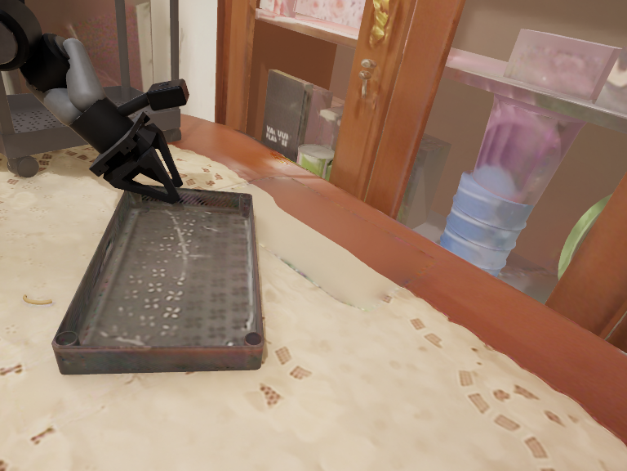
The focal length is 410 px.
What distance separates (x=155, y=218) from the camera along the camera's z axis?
536 mm

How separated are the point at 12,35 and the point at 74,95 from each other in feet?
0.242

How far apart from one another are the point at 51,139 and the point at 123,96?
25.9 centimetres

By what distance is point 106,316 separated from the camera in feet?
1.256

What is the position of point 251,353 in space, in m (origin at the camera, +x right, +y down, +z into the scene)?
(-0.053, 0.102, 0.352)

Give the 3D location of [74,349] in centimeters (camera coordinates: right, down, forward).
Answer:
(-18.5, 8.8, 31.6)

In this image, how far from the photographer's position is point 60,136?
58.4 cm

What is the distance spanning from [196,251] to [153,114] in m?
0.326

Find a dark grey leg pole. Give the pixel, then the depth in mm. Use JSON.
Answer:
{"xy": [122, 17], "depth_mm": 728}

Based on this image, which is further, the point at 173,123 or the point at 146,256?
the point at 173,123

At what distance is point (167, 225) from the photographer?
20.80 inches

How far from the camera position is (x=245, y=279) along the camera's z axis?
466 mm

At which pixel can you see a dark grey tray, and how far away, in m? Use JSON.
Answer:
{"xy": [210, 320], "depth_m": 0.403}

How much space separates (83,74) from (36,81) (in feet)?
0.174

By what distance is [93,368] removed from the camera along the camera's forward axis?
331 millimetres

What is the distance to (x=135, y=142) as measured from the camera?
18.52 inches

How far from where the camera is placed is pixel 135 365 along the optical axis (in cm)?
33.7

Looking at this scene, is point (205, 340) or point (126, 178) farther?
point (126, 178)

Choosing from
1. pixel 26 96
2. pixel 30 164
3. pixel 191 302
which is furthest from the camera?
pixel 26 96

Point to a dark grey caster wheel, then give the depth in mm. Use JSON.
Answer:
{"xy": [24, 166], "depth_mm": 561}
